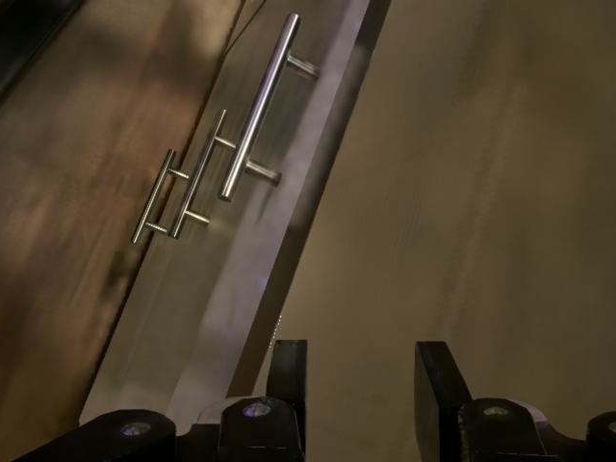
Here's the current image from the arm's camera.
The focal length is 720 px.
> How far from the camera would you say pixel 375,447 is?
approx. 32.8 centimeters
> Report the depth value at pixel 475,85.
approx. 36.5 centimeters
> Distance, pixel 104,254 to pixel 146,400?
approx. 61.3 centimeters
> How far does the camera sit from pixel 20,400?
approx. 111.6 centimeters
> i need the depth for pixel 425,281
approx. 34.5 centimeters
